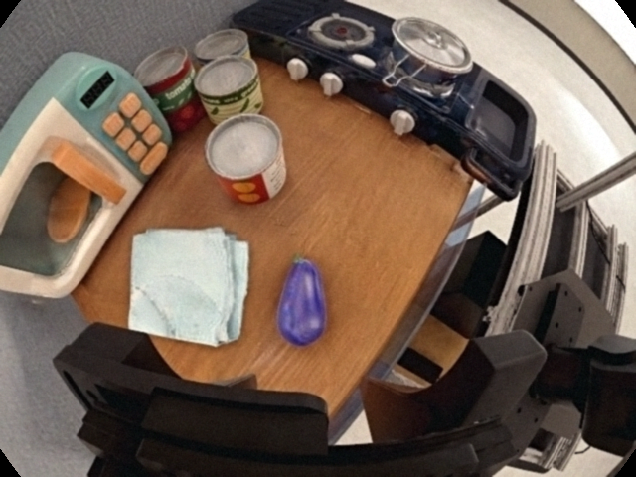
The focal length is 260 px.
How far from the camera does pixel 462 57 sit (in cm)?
21.8

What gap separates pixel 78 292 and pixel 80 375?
296mm

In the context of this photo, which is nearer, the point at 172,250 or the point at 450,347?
the point at 172,250

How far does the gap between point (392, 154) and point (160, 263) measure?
26.3 centimetres

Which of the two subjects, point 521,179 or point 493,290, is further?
point 493,290

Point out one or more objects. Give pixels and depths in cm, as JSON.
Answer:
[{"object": "purple eggplant", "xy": [303, 287], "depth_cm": 19.6}, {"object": "toy microwave", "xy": [96, 152], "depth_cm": 15.8}, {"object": "light blue cloth", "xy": [167, 301], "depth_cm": 21.2}]

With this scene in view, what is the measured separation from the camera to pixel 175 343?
0.209m

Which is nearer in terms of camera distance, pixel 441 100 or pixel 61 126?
pixel 61 126

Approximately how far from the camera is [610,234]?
286mm

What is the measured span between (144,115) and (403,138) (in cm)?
26.9

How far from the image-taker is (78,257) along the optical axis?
193mm

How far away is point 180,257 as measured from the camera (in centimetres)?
22.3

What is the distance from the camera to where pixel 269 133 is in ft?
0.692

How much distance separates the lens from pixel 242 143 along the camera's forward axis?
0.679 feet

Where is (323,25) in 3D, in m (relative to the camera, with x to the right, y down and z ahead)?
(0.007, -0.285, 0.270)

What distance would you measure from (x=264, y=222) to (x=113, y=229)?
7.08 inches

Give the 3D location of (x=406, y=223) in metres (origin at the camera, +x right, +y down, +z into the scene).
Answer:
(0.088, -0.015, 0.249)

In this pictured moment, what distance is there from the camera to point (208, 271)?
22.1 centimetres
